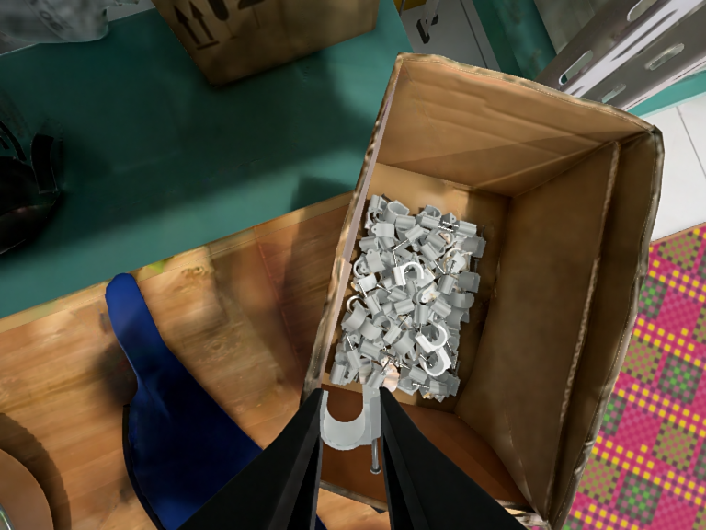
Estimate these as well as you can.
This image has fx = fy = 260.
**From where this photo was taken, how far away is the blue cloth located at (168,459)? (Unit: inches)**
8.9 inches

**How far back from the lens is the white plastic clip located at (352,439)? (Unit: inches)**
3.7 inches

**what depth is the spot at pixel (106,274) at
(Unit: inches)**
14.1 inches

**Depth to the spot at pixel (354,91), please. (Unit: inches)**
15.0 inches

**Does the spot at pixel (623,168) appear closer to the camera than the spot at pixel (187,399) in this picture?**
Yep

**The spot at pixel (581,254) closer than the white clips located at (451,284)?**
Yep

